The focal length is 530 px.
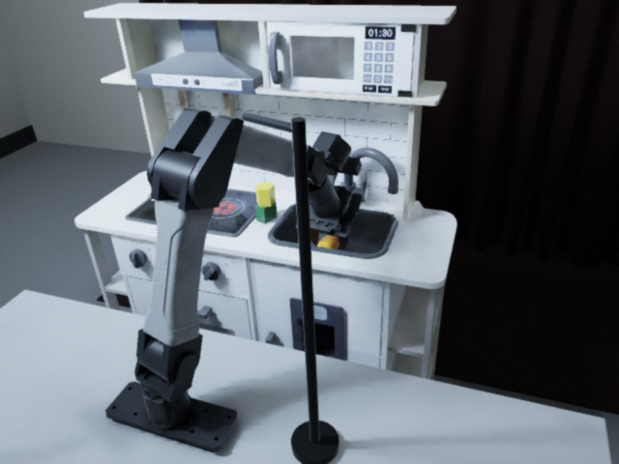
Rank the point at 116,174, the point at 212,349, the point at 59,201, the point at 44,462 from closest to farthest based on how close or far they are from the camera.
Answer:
the point at 44,462, the point at 212,349, the point at 59,201, the point at 116,174

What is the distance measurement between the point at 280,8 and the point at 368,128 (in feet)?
0.947

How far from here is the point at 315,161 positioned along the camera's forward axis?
0.872 metres

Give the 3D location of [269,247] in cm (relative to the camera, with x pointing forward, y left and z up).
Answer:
(101.8, 7.8, -3.1)

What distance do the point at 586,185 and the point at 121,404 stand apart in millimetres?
1572

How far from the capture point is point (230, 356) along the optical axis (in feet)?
3.052

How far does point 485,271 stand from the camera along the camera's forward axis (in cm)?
184.9

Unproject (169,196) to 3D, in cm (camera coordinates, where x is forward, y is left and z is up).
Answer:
(70.5, 18.7, 4.7)

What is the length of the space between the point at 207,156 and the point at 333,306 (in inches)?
18.13

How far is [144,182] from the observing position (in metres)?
1.298

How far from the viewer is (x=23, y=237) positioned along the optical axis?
7.187 feet

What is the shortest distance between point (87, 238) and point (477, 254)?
135.4 cm

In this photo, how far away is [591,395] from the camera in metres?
1.363

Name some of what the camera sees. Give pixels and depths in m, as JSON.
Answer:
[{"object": "yellow block", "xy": [267, 191], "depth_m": 1.066}, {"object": "tap spout", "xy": [394, 188], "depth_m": 1.056}, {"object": "green block", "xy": [264, 213], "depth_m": 1.083}, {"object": "microwave door", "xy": [317, 65], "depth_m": 0.968}]

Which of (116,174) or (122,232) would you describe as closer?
(122,232)

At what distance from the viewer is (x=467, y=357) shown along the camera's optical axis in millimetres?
1498

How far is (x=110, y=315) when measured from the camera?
1040 millimetres

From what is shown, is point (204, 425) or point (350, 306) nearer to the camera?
point (204, 425)
